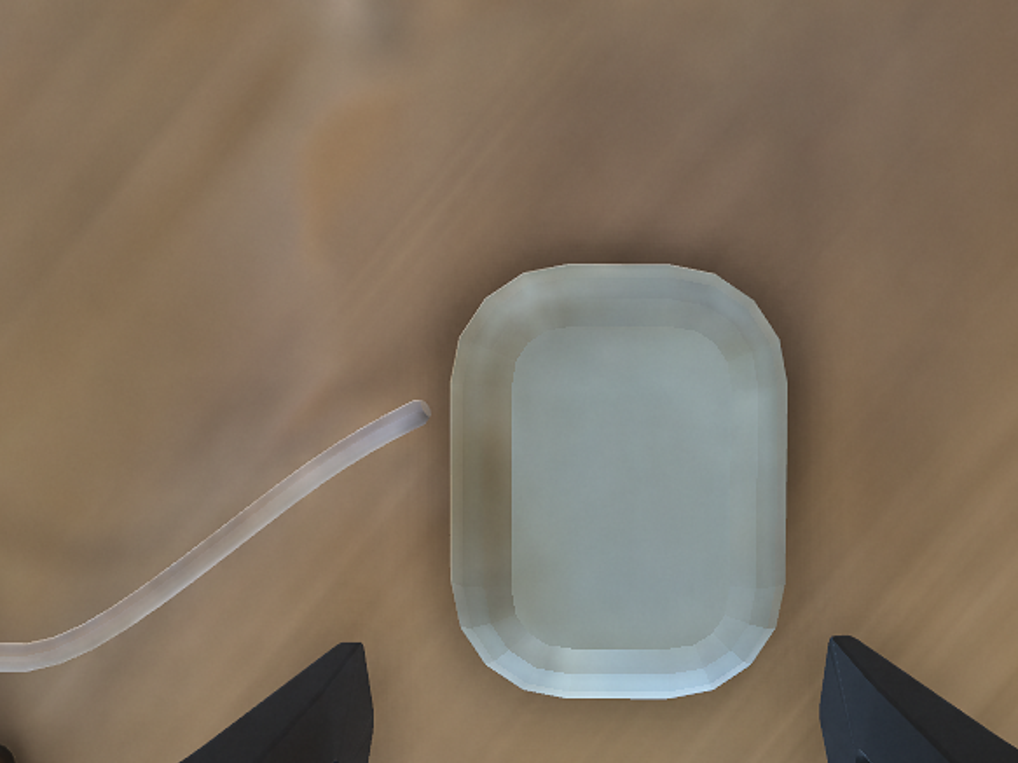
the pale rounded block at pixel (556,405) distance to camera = 11 centimetres.
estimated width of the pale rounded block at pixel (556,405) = 4 centimetres.
